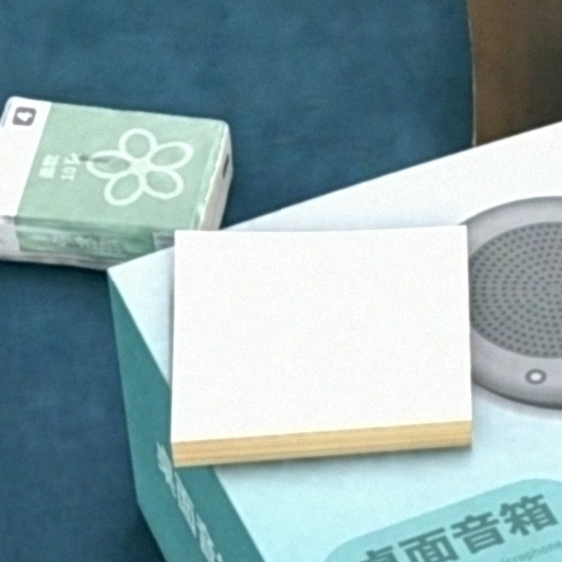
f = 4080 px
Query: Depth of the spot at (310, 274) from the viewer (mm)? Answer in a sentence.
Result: The spot at (310, 274) has a depth from the camera of 1090 mm.
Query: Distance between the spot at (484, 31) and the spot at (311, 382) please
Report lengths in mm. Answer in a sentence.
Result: Measured in 3D, the distance from the spot at (484, 31) to the spot at (311, 382) is 200 mm.
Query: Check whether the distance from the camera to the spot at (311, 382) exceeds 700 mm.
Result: yes
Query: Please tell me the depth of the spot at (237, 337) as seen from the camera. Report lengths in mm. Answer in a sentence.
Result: The spot at (237, 337) is at a depth of 1075 mm.
